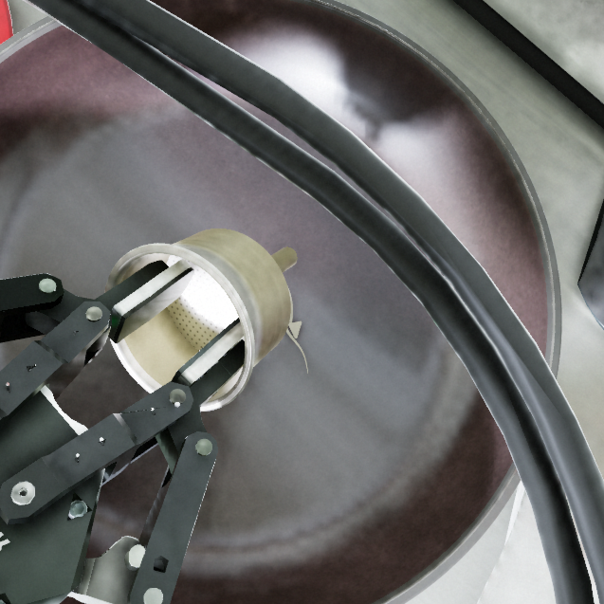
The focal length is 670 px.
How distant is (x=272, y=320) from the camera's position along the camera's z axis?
260 mm

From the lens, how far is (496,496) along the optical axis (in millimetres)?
296

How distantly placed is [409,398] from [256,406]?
3.19 inches

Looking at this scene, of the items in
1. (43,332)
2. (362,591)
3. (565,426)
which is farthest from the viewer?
(362,591)

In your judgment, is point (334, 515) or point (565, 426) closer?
point (565, 426)

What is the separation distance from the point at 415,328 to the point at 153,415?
0.602ft

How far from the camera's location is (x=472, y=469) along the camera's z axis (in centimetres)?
32.1

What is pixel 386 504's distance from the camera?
0.335m

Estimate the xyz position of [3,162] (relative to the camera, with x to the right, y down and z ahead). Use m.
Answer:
(-0.153, -0.072, 0.342)

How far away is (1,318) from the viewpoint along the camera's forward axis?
8.84 inches

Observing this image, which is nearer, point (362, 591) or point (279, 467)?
point (362, 591)

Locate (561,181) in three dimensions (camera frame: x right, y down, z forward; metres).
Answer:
(0.154, -0.071, 0.400)

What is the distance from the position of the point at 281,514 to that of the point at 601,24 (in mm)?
299

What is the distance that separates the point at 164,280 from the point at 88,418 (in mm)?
120

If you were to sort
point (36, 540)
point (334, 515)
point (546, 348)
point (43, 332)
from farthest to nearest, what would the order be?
point (334, 515) → point (546, 348) → point (43, 332) → point (36, 540)

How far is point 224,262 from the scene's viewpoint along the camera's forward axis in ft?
0.812

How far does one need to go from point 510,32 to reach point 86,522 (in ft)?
1.180

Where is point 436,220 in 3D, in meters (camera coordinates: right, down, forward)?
(0.018, -0.011, 0.088)

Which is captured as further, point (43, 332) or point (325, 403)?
point (325, 403)

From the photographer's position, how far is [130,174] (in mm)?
365

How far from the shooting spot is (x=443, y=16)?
16.36 inches

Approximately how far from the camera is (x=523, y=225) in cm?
33.6
